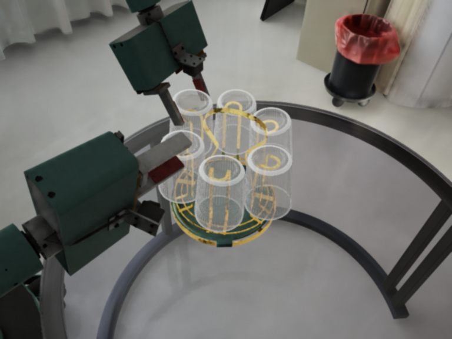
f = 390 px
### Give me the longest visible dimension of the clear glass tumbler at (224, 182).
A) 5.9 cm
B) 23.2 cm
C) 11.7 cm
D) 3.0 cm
C) 11.7 cm

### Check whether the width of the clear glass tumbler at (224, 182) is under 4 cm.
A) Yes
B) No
B) No

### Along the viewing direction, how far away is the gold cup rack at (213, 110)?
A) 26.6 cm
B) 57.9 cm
B) 57.9 cm

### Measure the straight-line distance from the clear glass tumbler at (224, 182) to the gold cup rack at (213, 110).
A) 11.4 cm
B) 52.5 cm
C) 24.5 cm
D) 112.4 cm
A) 11.4 cm

